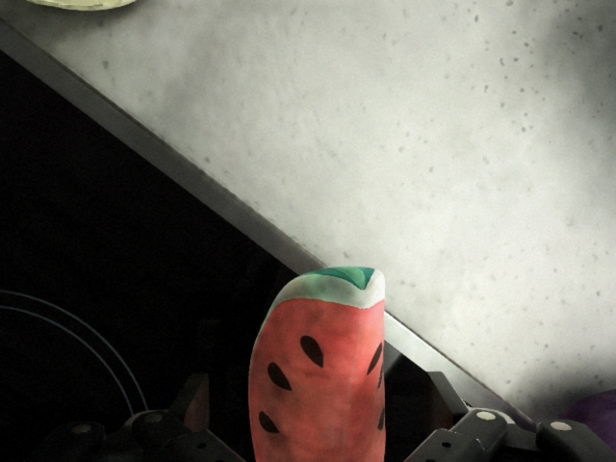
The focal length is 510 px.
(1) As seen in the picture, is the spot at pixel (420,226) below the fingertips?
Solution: No.
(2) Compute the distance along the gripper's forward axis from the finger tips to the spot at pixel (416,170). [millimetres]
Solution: About 24 millimetres.
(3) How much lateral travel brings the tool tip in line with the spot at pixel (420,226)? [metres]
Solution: Right: 0.04 metres.
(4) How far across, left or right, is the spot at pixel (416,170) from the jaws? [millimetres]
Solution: Right: 42 millimetres.
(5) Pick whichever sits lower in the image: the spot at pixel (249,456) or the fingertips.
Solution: The spot at pixel (249,456).
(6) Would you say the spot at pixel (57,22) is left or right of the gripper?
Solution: Left.
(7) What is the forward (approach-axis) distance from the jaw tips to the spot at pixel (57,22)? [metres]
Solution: About 0.02 metres.
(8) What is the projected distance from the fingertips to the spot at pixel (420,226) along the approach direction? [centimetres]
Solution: About 2 centimetres.
